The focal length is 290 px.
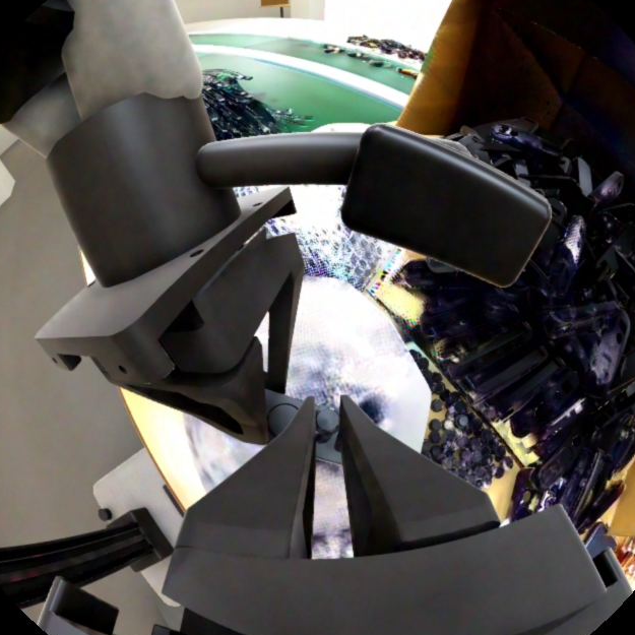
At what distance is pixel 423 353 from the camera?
10.58 inches

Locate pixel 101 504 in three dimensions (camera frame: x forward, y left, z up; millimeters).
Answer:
(580, 673, -581)

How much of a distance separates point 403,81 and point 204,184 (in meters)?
0.991

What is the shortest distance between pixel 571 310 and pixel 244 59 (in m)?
1.288

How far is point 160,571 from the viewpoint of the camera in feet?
1.664

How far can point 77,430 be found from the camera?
851 millimetres

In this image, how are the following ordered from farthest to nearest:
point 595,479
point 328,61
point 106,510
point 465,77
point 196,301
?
point 328,61 > point 106,510 > point 465,77 > point 595,479 > point 196,301

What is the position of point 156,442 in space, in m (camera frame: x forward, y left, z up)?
(0.227, 0.153, -0.119)

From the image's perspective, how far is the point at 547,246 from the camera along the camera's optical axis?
21.2 cm

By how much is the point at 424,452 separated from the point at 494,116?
0.512 m

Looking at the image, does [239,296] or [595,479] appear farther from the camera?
[595,479]

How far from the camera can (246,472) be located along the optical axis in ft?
0.173

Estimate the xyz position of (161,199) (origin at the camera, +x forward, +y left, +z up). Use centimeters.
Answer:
(6.0, 3.9, 2.9)

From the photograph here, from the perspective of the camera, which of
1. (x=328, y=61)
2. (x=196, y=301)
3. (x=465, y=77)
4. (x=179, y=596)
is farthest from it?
(x=328, y=61)

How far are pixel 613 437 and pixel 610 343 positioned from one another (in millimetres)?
151

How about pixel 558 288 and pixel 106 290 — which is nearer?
pixel 106 290

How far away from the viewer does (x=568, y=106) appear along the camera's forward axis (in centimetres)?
31.2

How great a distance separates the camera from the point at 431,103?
0.974 feet

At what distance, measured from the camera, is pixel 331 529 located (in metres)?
0.171

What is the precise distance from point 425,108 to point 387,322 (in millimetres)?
316

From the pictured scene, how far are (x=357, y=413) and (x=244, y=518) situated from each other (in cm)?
5.6

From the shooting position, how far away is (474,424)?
227 mm

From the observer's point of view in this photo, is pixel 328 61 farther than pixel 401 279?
Yes
